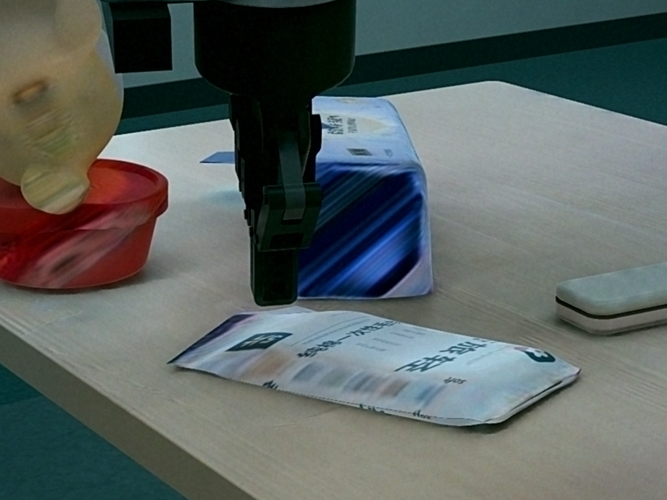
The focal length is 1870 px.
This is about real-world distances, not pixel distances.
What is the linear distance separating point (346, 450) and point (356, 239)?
0.22 meters

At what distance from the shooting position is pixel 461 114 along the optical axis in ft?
4.97

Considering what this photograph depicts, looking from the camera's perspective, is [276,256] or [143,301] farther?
[143,301]

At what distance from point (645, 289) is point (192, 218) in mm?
342

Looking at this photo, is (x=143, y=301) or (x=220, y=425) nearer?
(x=220, y=425)

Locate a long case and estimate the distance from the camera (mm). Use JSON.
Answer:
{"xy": [617, 313], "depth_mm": 994}

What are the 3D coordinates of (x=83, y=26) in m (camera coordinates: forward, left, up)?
(1.019, 0.137, 0.122)

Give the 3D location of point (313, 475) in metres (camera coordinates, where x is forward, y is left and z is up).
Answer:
(0.823, 0.009, -0.100)

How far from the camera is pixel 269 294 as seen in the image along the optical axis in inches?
36.25

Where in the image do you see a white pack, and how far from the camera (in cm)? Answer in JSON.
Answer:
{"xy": [290, 349], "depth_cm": 93.7}

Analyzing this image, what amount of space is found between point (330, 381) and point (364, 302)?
15.1cm

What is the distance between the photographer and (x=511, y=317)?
1027 mm

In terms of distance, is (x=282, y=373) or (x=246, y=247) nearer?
(x=282, y=373)

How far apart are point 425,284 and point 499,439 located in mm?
214

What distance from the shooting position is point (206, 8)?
2.741ft

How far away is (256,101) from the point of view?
863mm

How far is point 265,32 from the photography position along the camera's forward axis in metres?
0.82

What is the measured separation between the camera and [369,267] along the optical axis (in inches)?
41.34

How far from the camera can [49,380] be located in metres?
0.98
